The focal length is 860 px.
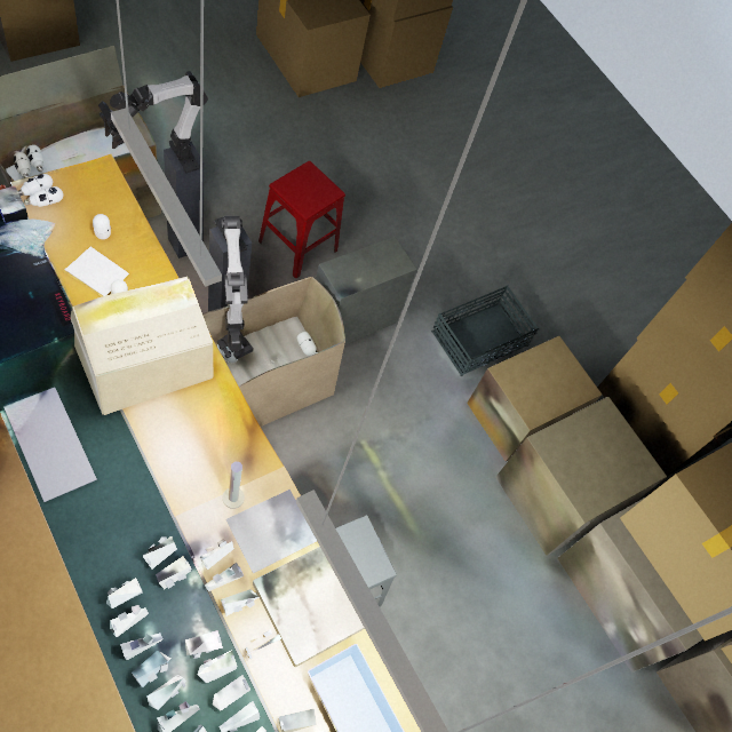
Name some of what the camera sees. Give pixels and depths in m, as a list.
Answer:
- pale rectangular sheet [52, 427]: 3.287 m
- red stool [300, 197]: 4.299 m
- white paper sheet [88, 268]: 3.640 m
- cream cardboard box [143, 347]: 3.197 m
- small rectangular box [13, 199]: 3.685 m
- crumpled blue white sheet [29, 239]: 3.652 m

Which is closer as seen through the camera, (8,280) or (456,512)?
(8,280)

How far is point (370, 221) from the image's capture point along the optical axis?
490.9 centimetres

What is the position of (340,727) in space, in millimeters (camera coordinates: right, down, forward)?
(-87, 1229, 2937)

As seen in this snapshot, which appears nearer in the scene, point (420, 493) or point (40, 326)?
point (40, 326)

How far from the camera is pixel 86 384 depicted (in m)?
3.40

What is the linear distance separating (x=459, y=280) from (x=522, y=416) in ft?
3.56

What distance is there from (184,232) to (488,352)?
2.26 meters

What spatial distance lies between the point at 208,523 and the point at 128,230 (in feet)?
4.53

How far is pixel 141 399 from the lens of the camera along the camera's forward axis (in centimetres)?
336.9

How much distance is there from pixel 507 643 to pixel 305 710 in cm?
128.3

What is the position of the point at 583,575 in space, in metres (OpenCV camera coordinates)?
(0.995, 0.958, 3.949)

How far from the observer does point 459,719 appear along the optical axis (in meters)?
3.68

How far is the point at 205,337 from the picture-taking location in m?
3.27

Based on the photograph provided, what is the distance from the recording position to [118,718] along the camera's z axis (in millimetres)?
2839

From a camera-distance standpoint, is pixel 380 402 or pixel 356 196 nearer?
pixel 380 402

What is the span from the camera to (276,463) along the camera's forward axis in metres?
3.37

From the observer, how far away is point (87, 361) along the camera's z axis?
129.99 inches
